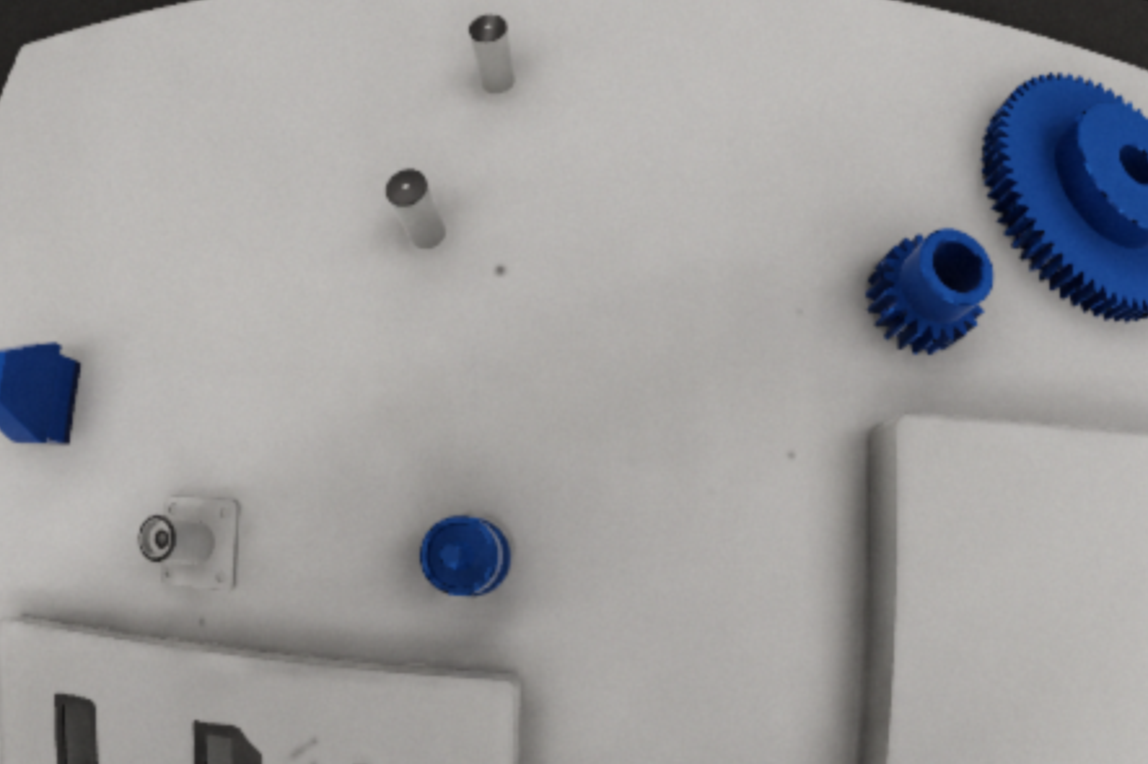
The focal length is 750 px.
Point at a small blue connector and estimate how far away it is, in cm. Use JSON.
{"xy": [454, 552], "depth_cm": 11.2}
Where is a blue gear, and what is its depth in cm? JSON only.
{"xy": [903, 283], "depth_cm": 13.0}
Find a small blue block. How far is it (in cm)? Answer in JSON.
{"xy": [27, 400], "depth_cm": 11.7}
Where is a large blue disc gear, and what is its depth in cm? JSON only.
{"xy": [1076, 169], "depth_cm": 13.0}
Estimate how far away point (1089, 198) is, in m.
0.13
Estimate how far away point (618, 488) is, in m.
0.14
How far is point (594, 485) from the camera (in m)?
0.14
